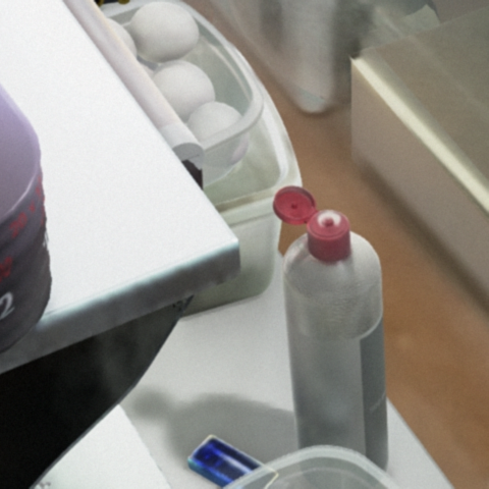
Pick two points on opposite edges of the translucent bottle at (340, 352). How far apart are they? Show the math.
Actual span ≈ 6.2 cm
Opposite edges: (288, 355), (383, 351)
Span in the image = √((383 - 288)² + (355 - 351)²) = 95 px
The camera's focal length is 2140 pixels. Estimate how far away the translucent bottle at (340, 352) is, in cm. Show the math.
Distance = focal length · actual span / span in the image = 2140 · 6.2 / 95 = 139.7 cm
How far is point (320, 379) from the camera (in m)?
1.372
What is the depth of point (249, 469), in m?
1.470
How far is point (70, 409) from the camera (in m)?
0.816
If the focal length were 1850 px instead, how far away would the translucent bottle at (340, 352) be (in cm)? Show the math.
Distance = focal length · actual span / span in the image = 1850 · 6.2 / 95 = 120.7 cm
